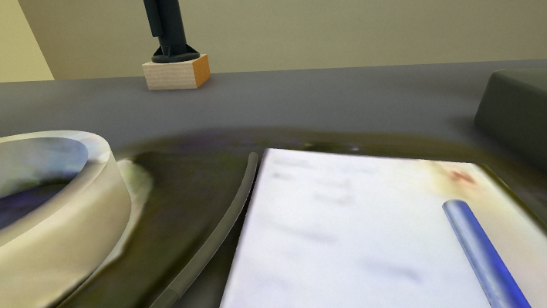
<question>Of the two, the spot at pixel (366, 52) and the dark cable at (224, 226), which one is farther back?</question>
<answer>the spot at pixel (366, 52)</answer>
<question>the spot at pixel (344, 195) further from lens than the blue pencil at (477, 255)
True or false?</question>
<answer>true</answer>
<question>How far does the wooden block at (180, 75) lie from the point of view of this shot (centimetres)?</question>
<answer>24.8 cm</answer>
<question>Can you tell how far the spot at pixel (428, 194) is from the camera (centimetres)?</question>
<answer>9.1 cm</answer>
